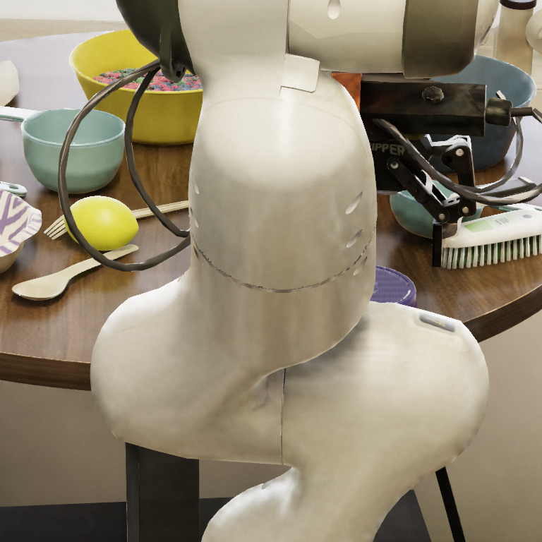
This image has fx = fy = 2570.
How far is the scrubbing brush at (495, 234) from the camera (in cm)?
227.8
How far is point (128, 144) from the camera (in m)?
1.800
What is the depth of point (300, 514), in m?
1.656
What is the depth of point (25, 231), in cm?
208.8
